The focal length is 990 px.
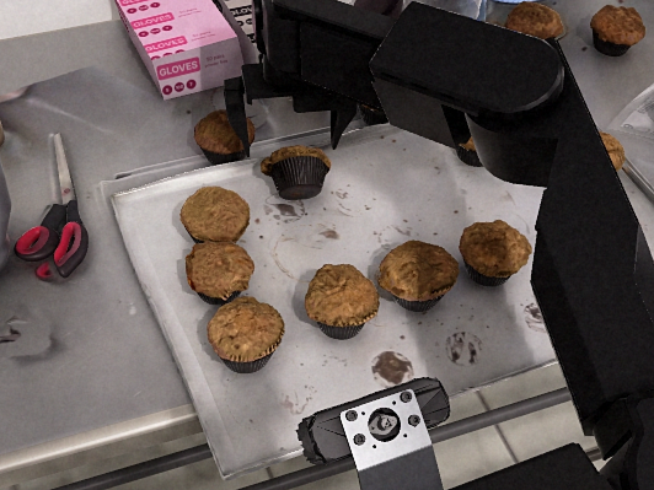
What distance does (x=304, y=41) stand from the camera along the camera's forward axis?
0.960 meters

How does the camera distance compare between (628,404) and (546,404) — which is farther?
(546,404)

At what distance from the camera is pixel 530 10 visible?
138.0cm

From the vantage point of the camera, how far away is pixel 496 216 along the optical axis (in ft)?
3.886

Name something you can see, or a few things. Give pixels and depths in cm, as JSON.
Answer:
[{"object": "pink glove box", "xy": [185, 33], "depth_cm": 131.6}, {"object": "brown muffin", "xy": [293, 179], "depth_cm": 114.9}]

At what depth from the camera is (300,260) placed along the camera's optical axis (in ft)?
3.695

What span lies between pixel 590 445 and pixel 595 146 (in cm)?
137.9

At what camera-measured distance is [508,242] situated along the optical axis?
107.9 cm

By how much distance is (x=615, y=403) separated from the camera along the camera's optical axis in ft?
2.258

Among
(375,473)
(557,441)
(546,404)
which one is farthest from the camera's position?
(557,441)

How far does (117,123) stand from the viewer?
4.199 ft

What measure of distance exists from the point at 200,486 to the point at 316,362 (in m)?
1.011

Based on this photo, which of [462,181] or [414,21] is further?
[462,181]

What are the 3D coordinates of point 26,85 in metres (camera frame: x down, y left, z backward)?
(-0.215, 0.404, -1.326)

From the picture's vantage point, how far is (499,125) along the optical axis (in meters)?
0.831

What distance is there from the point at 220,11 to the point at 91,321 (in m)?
0.534

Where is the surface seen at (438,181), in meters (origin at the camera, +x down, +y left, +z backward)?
(-0.079, -0.137, -1.223)

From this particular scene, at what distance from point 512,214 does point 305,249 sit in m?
0.255
